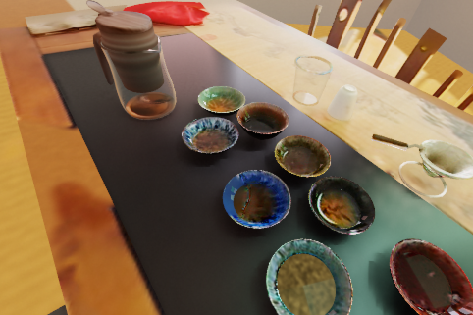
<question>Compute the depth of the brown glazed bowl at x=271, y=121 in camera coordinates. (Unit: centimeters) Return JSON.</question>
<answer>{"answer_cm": 34.9}</answer>
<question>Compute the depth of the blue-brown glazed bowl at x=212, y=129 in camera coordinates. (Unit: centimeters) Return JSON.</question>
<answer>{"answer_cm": 33.0}</answer>
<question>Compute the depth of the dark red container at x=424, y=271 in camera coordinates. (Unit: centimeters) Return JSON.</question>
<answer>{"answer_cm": 22.4}</answer>
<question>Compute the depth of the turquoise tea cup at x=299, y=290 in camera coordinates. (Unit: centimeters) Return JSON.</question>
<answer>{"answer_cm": 20.0}</answer>
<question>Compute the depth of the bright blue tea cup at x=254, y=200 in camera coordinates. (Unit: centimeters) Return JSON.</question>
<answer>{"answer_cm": 25.7}</answer>
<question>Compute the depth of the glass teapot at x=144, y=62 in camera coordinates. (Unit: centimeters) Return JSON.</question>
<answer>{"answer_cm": 28.4}</answer>
